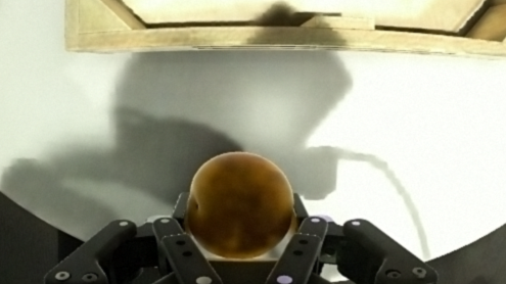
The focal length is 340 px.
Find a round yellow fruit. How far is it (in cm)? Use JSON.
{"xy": [251, 216], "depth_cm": 15.5}
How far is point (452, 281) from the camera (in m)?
1.049
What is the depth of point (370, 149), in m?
0.216
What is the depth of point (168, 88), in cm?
21.4
